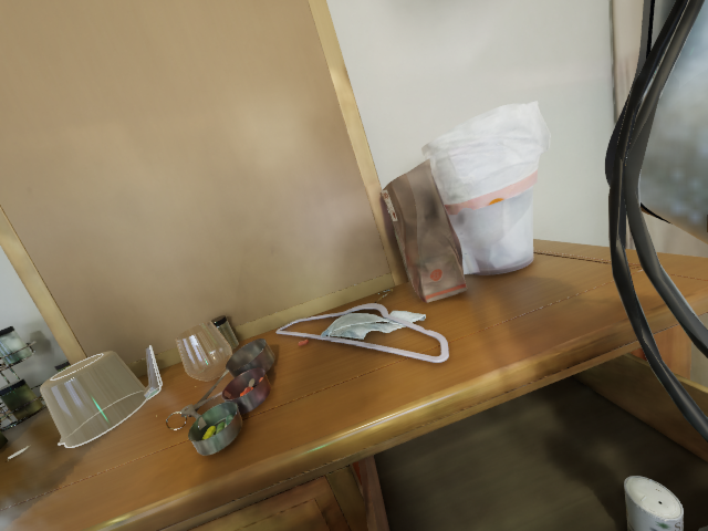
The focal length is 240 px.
Input: Now find how far the steel measuring cups near [243, 367] is from the brown paper bag near [408, 198]. A rough figure will do.
Output: 46 cm.
Input: Now find how far the clear stemless glass near [198, 364] is from the translucent plastic container near [68, 397]. A rough figure will do.
Output: 21 cm.
Input: Which sits further from the lens, the brown paper bag near [408, 198] or the steel measuring cups near [243, 367]?
Output: The brown paper bag.
Input: For this image, determine the depth of the clear stemless glass near [198, 364]. A rough figure will do.
Output: 47 cm.
